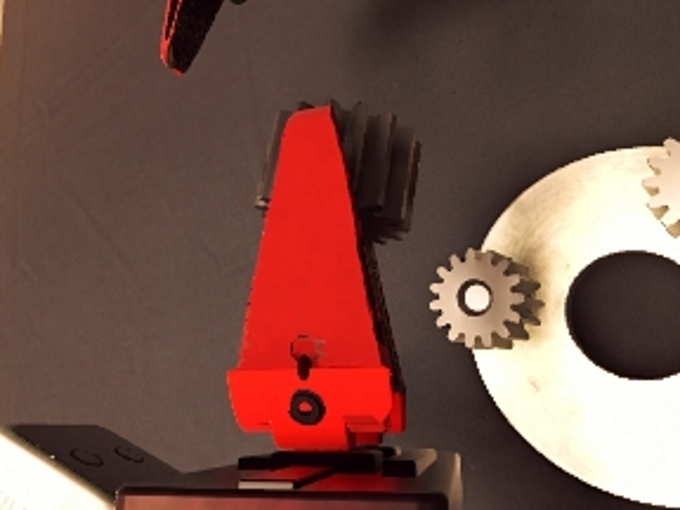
estimated 3D distance, pixel 367,421 to pixel 159,433 (inches) = 13.3
line length pixel 541,46 to pixel 449,239 (inches) = 4.2
pixel 419,211 depth (inches) = 11.8
